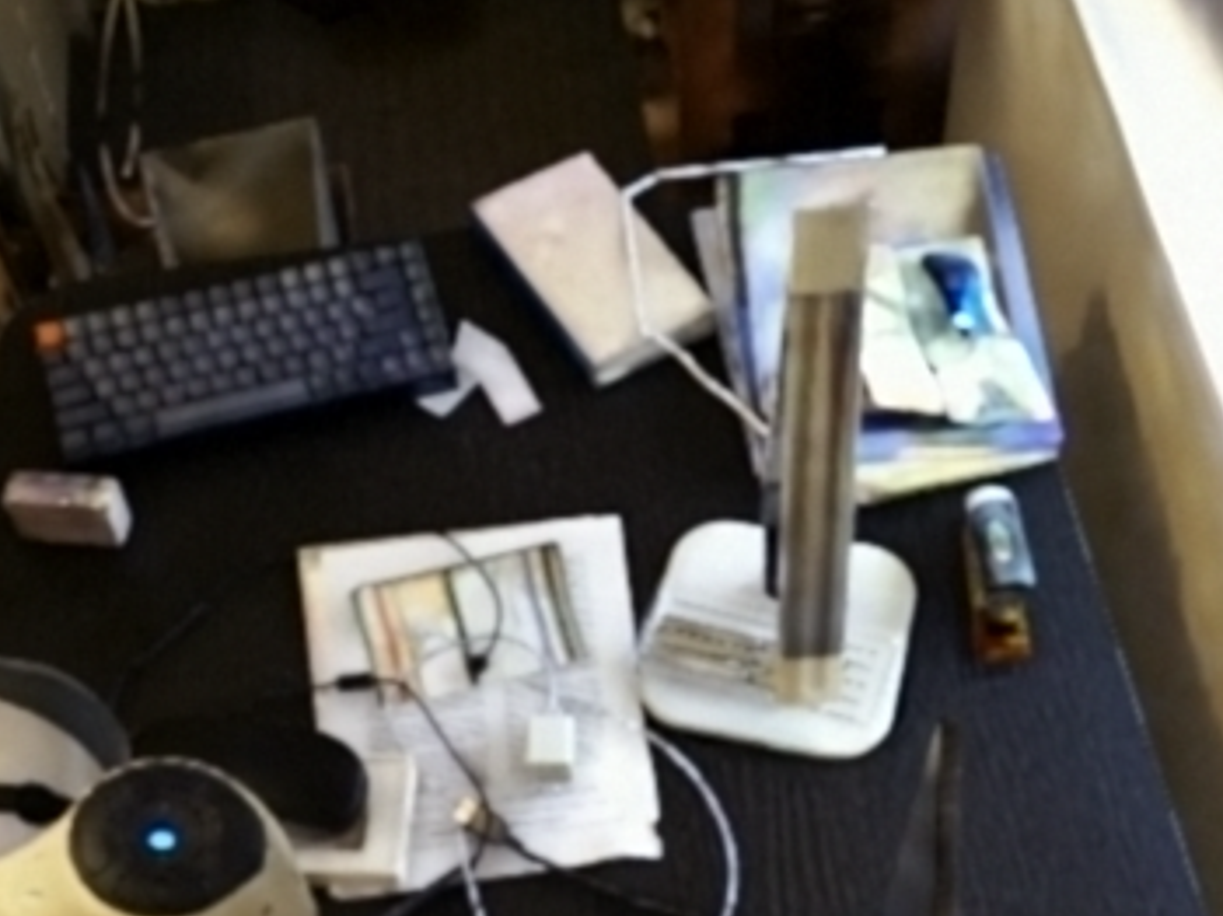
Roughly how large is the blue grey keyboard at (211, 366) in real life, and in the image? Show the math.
True span ≈ 30.2 cm
Endpoints: (49, 405), (439, 313)
Span in the image = √((439 - 49)² + (405 - 313)²) = 401 px
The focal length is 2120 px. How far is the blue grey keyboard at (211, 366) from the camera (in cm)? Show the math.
Depth = focal length × true span / span in the image = 2120 × 30.2 / 401 = 159.7 cm
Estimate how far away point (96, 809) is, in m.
0.78
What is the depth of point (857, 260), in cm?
114.9
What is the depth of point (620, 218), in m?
1.68
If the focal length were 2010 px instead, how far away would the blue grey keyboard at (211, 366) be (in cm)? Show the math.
Depth = focal length × true span / span in the image = 2010 × 30.2 / 401 = 151.4 cm
